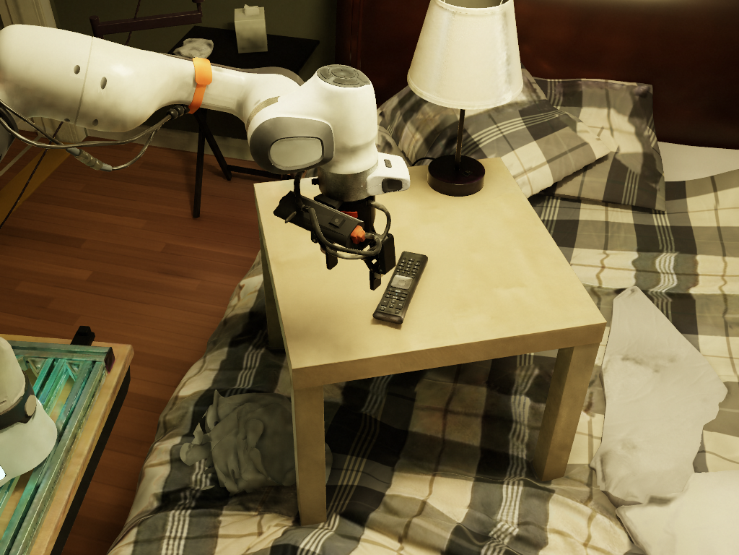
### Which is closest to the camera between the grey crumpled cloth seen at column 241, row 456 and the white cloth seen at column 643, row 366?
The grey crumpled cloth is closest.

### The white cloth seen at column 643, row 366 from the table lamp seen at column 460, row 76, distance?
~0.84 m

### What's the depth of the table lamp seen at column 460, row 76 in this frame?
It's about 1.49 m away.

